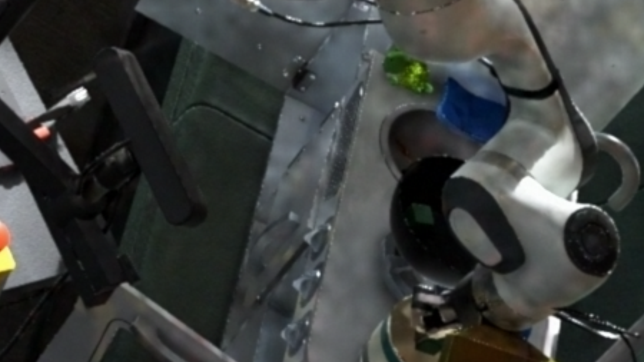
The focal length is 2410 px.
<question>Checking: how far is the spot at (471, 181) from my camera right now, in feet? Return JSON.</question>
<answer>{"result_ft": 7.9}</answer>
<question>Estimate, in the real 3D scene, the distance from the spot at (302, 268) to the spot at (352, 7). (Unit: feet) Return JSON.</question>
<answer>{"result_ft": 1.6}</answer>
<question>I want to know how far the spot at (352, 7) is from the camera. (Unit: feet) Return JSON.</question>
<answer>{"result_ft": 10.9}</answer>
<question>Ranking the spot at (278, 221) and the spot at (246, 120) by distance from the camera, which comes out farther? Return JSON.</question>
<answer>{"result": "spot at (246, 120)"}</answer>
